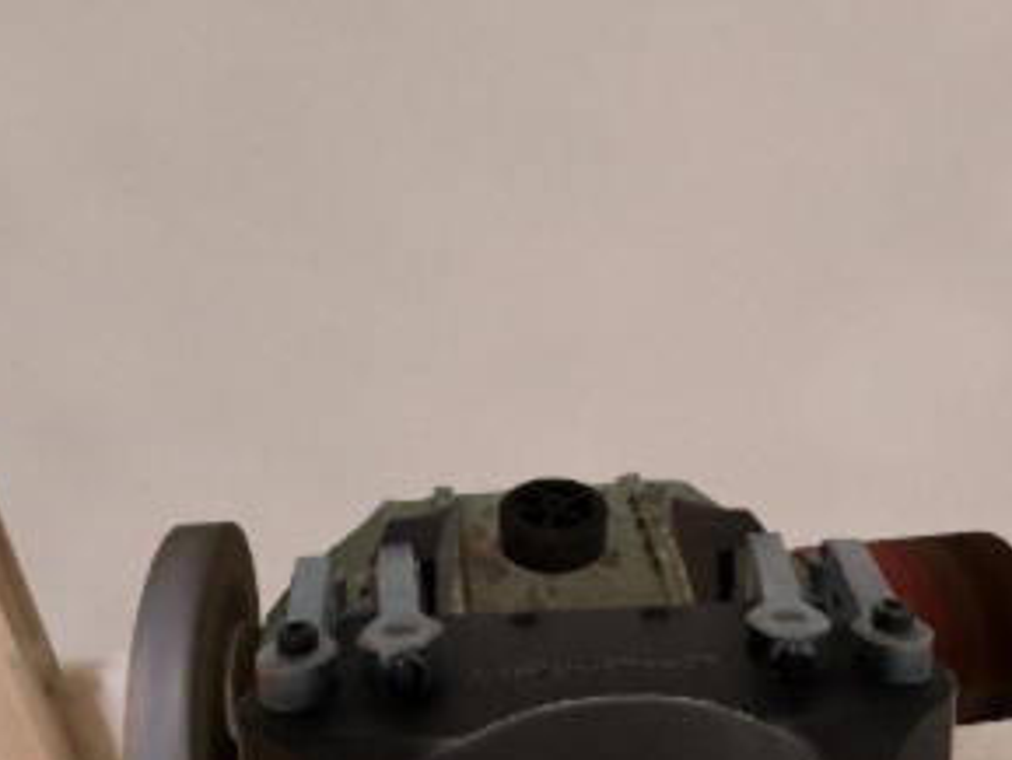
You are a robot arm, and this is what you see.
Query: Planning a pinch grasp on the small black wheel located at <565, 537>: how wide is it?
Result: 1.6 in.
